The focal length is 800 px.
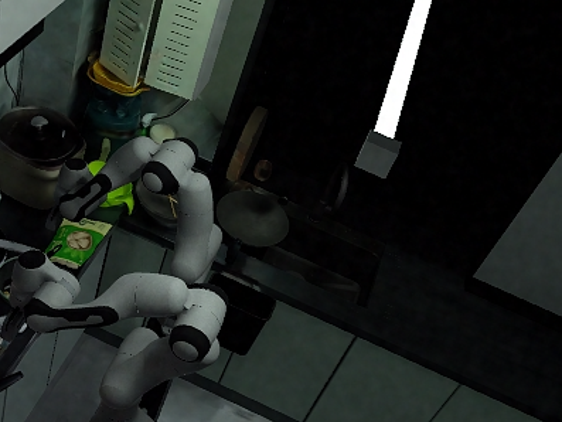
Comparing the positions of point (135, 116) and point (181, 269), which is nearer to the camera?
point (181, 269)

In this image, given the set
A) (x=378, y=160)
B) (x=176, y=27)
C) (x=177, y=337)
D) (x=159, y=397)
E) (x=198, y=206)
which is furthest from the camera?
(x=159, y=397)

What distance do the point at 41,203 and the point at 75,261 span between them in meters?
0.276

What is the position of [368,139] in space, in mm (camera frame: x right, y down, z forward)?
(115, -94, 1067)

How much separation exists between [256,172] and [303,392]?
0.950 meters

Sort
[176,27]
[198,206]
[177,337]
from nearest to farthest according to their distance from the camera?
1. [177,337]
2. [198,206]
3. [176,27]

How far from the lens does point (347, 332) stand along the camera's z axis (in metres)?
3.094

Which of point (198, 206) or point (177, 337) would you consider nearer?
point (177, 337)

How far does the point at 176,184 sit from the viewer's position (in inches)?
92.17

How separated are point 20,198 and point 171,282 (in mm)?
1207

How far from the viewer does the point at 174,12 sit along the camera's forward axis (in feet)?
9.077

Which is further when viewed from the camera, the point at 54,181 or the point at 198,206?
the point at 54,181

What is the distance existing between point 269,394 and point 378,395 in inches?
19.10

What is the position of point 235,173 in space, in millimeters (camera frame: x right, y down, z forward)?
(-183, -151, 3230)

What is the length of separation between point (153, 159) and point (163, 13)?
2.262ft

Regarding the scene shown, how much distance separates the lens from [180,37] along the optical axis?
2829 mm

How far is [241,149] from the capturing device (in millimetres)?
3168

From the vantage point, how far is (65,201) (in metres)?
2.538

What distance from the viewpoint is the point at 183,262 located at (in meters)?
2.466

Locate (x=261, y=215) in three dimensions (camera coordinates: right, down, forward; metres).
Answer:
(-0.082, 0.020, 3.308)

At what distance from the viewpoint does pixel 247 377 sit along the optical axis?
3.438 m

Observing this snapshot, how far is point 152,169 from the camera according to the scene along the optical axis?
231.2cm

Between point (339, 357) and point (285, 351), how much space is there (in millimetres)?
224
